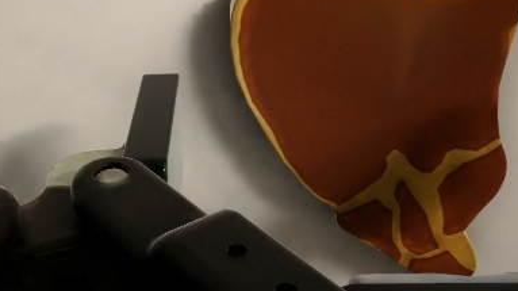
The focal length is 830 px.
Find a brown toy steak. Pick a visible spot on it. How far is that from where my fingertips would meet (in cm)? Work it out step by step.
Where the fingertips would meet: at (368, 96), depth ~ 17.6 cm
Brown toy steak: at (398, 65), depth ~ 18.5 cm
Ahead = object depth - fingertip depth = 18.5 - 17.6 = 0.9 cm
Right of the fingertips ~ 0.8 cm
Down from the fingertips ~ -0.6 cm
Total distance = sqrt(ahead**2 + right**2 + down**2) = sqrt(0.9**2 + 0.8**2 + (-0.6)**2) = 1.3 cm
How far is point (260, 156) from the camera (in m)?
0.205
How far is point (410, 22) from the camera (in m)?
0.181
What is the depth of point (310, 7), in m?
0.179
